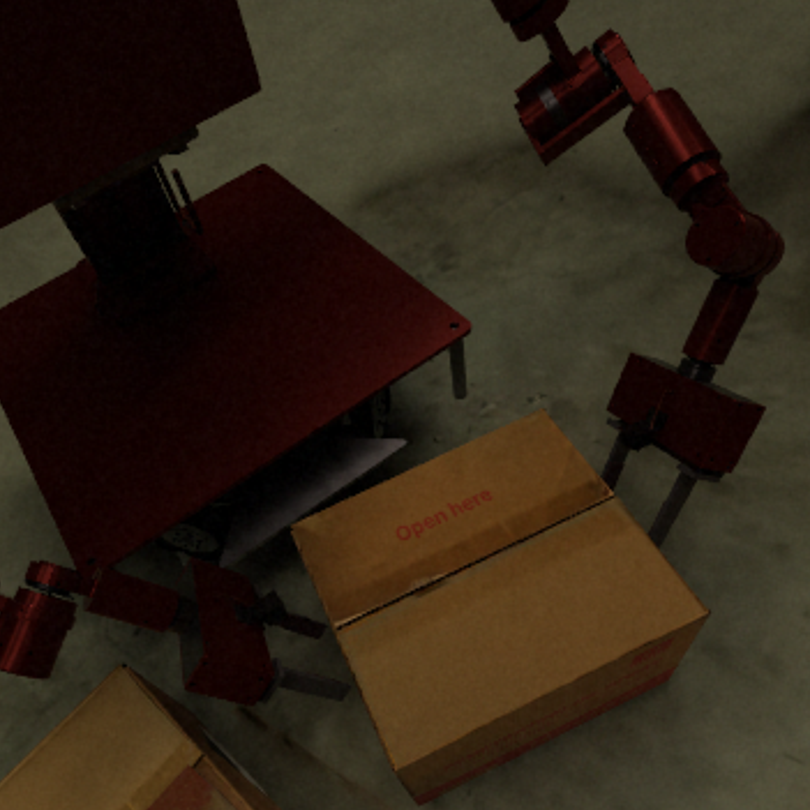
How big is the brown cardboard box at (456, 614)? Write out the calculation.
Physical span ≈ 33.7 cm
Endpoints: (348, 669), (639, 523)
Span in the image = √((639 − 348)² + (669 − 523)²) = 326 px
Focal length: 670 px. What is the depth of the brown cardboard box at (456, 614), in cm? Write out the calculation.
Depth = focal length × physical span / span in the image = 670 × 33.7 / 326 = 69.3 cm
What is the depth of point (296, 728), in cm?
87.7
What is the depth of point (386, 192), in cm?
148.9
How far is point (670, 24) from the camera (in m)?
1.652
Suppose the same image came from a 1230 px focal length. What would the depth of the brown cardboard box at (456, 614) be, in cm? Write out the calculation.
Depth = focal length × physical span / span in the image = 1230 × 33.7 / 326 = 127.2 cm
